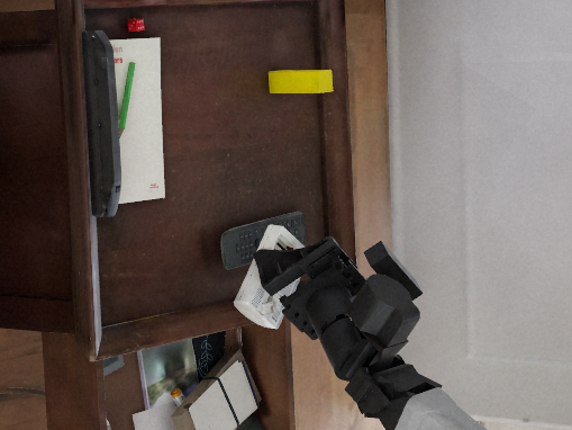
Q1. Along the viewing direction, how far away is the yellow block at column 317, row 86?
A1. That's 7.9 feet.

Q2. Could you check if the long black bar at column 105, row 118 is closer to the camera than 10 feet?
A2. yep

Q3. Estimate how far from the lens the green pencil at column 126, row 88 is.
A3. Roughly 7.4 feet.

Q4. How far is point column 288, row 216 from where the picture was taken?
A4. 8.1 feet or so.

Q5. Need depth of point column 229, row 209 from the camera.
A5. Its depth is about 7.9 feet.

